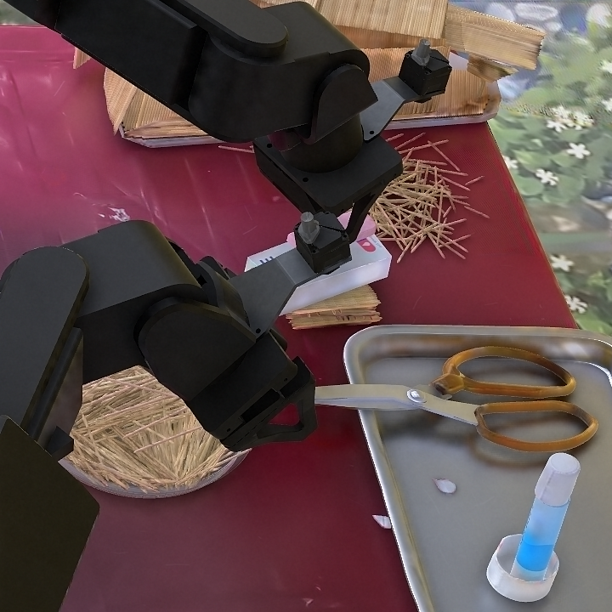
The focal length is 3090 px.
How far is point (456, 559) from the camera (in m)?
2.021
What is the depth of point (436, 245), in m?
2.263
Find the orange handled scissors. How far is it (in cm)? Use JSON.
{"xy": [342, 397], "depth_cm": 208.0}
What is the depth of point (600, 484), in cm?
211.3
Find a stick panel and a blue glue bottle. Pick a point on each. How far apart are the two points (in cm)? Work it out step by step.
Stick panel: at (294, 321), depth ≈ 216.0 cm
Blue glue bottle: at (542, 518), depth ≈ 197.2 cm
Gap across the image ≈ 21.4 cm
Depth gap = 216.0 - 197.2 = 18.8 cm
Distance = √(gap across the image² + depth gap²) = √(21.4² + 18.8²) = 28.5 cm
